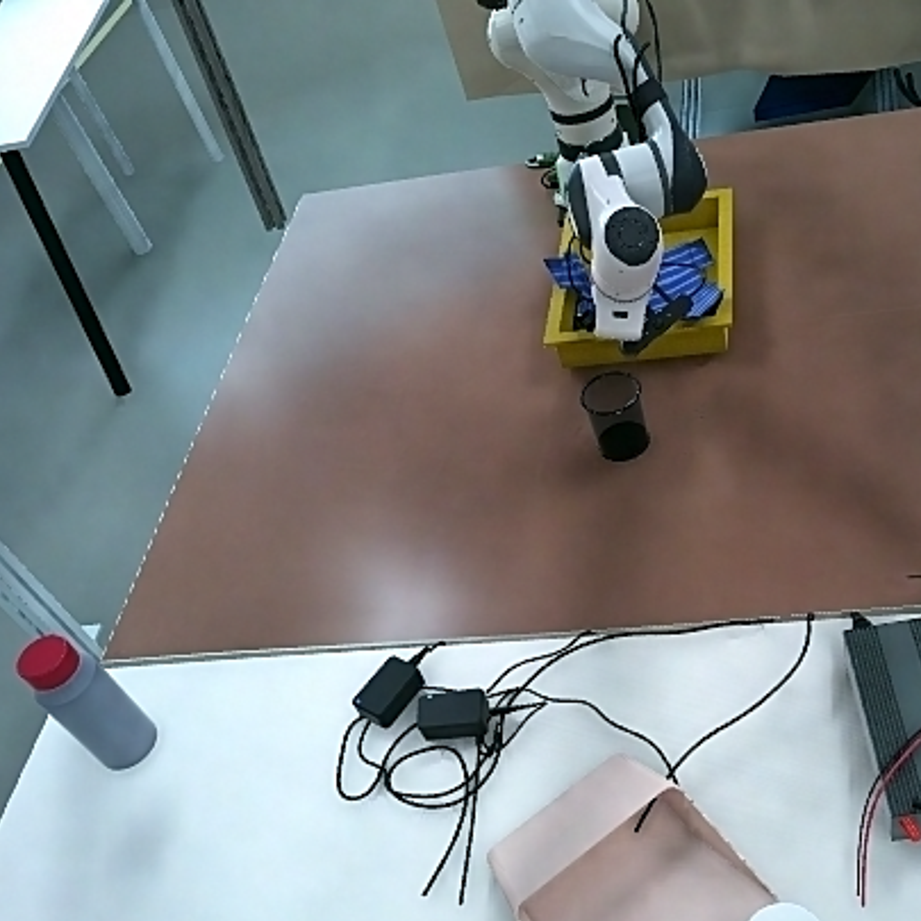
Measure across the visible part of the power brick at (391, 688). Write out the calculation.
Real size ≈ 8.9 cm
Edge pixels: (366, 719), (411, 664)
Apparent size = √((411 − 366)² + (719 − 664)²) = 71 px
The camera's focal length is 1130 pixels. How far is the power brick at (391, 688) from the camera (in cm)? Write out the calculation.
Depth = focal length × real size / apparent size = 1130 × 8.9 / 71 = 141.6 cm
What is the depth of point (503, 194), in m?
2.24
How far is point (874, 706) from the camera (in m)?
1.26
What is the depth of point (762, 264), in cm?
192.4
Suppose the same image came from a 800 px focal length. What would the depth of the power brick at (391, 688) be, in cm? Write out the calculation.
Depth = focal length × real size / apparent size = 800 × 8.9 / 71 = 100.3 cm
